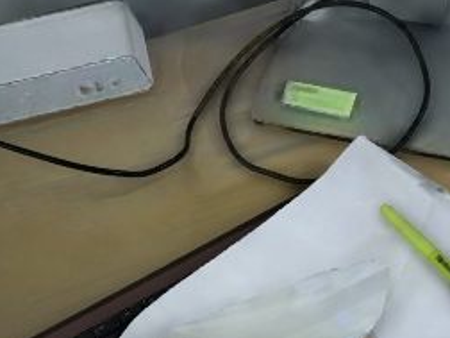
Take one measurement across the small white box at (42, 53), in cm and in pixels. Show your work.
Actual size ≈ 9.3 cm
Edges: (34, 15), (56, 112)
Size in the image = √((56 − 34)² + (112 − 15)²) = 99 px
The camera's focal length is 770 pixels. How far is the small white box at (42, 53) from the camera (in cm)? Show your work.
Depth = focal length × actual size ÷ size in the image = 770 × 9.3 ÷ 99 = 72.3 cm
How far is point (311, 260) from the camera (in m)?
0.59
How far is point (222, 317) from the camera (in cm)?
48.4
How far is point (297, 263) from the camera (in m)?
0.59
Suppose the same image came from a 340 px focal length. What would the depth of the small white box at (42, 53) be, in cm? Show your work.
Depth = focal length × actual size ÷ size in the image = 340 × 9.3 ÷ 99 = 31.9 cm
